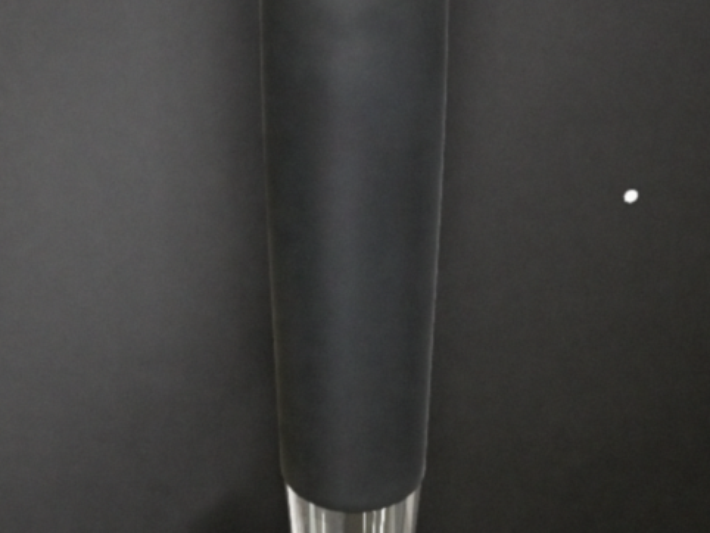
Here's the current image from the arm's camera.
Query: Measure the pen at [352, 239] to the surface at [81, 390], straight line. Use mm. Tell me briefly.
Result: Looks like 47 millimeters.
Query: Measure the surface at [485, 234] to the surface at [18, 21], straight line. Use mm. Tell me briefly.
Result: Looks like 44 millimeters.
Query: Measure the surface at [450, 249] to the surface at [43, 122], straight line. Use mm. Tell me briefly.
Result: Looks like 38 millimeters.
